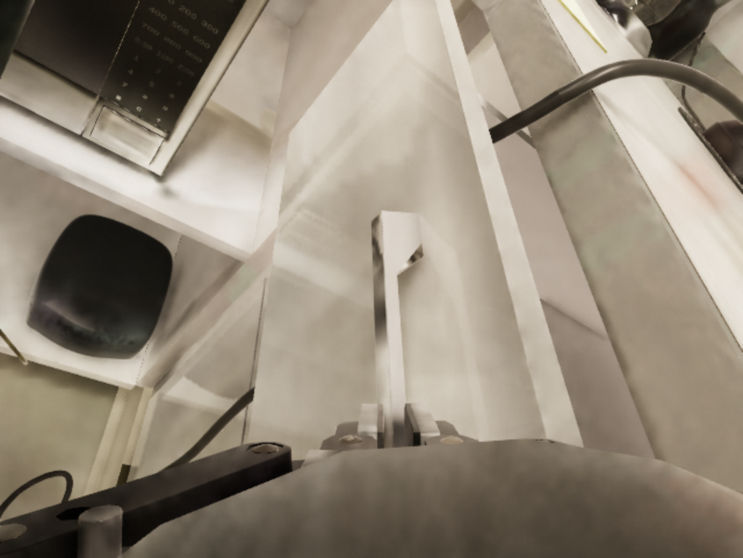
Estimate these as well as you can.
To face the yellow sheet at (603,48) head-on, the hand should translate 192 mm right and 252 mm up.
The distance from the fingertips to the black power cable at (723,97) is 271 mm.
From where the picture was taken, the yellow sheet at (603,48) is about 444 mm away.
